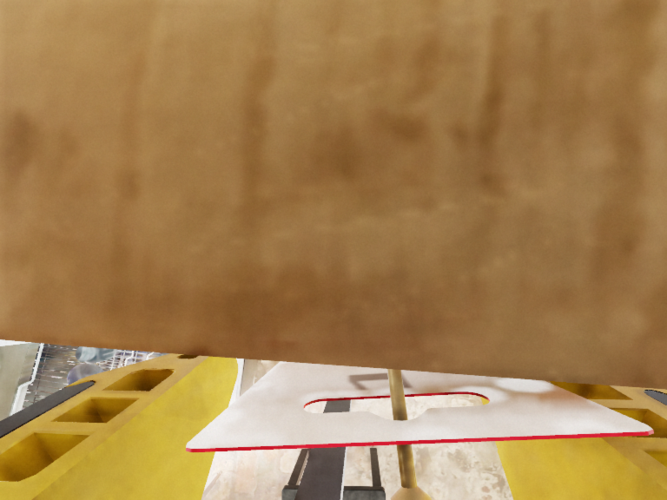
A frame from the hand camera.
> Say whether the arm needs to shift left or right to align with the spot at pixel (304, 489).
Left
> Say whether the arm needs to shift left or right to align with the spot at pixel (333, 490).
Left
> If I want the fingers aimed exactly at the spot at pixel (340, 476), how do I shift them without going forward (inches)? Roughly is fine.
0 inches left; 11 inches down
> Vertical misalignment, gripper frame, to the spot at pixel (333, 490): how much and which way (inches)? Roughly is fine.
10 inches down
> How far ahead of your fingertips is the spot at pixel (333, 490), counting only the way the gripper faces (inches)? Roughly is fine.
About 3 inches
> How far should the fingers shift up or down, in the wrist frame, to be in line with the spot at pixel (304, 489) (inches)? Roughly is fine.
10 inches down
